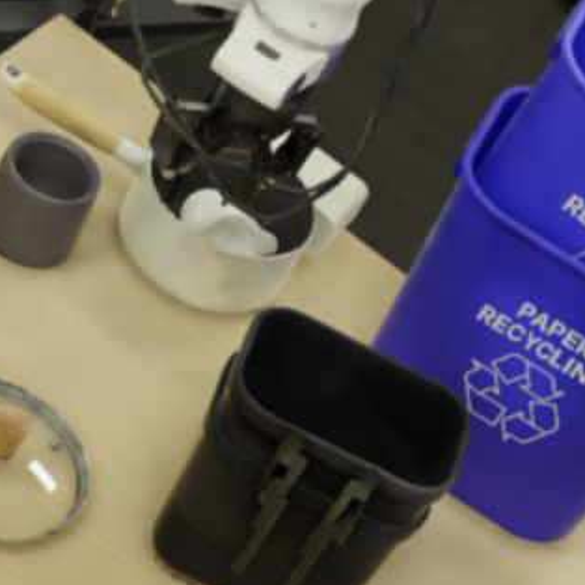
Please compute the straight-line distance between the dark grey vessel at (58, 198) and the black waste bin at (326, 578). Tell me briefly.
About 0.47 meters, straight-line.
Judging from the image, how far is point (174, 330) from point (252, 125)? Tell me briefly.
Looks like 0.23 meters.
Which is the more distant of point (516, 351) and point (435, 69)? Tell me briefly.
Point (435, 69), I'd say.
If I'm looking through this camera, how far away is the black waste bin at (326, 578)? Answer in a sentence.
That's 2.18 meters.
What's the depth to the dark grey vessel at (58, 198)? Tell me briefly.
Close to 2.45 meters.
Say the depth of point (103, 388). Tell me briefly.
About 2.35 meters from the camera.
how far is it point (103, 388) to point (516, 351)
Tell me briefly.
Estimated: 0.35 meters.
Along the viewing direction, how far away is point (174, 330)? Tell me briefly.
Estimated at 2.43 meters.
